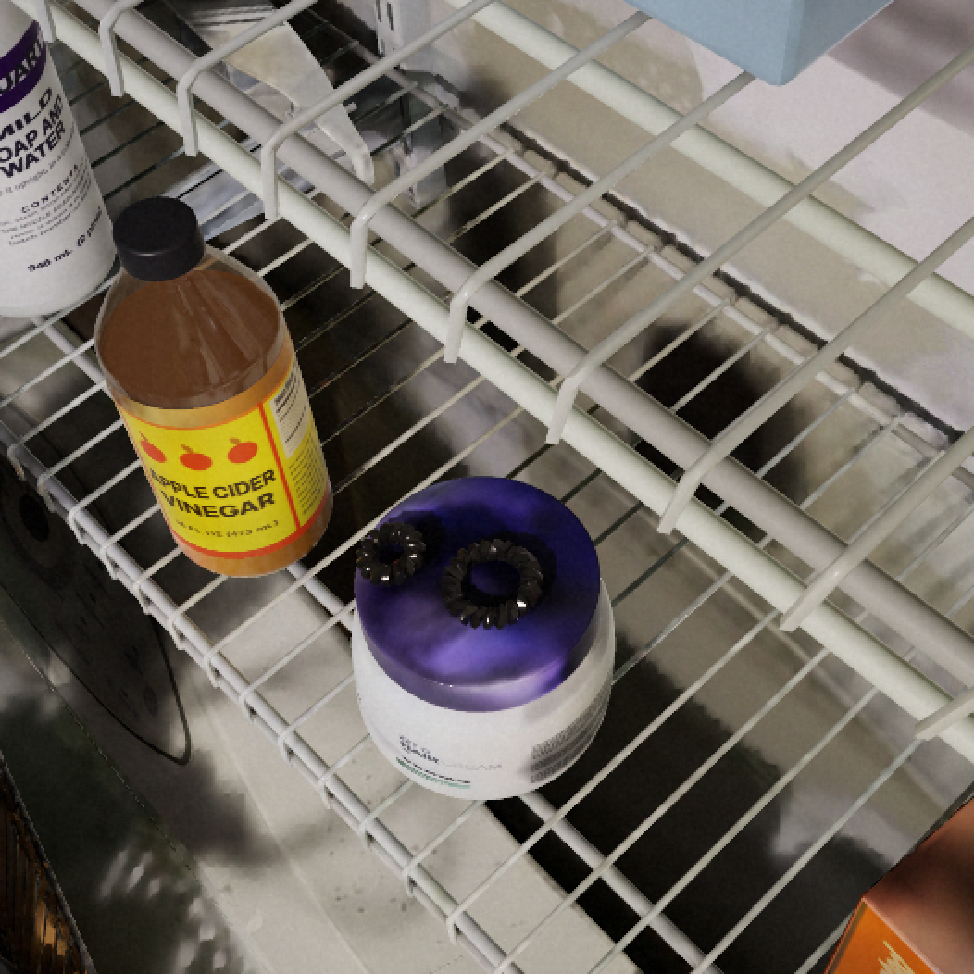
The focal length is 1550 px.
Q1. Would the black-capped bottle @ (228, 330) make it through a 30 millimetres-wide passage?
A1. No.

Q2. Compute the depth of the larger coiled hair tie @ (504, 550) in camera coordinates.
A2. 555 millimetres.

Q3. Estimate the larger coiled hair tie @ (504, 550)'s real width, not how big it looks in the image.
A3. 36 millimetres.

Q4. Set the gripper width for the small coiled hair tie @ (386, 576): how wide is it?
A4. 25 millimetres.

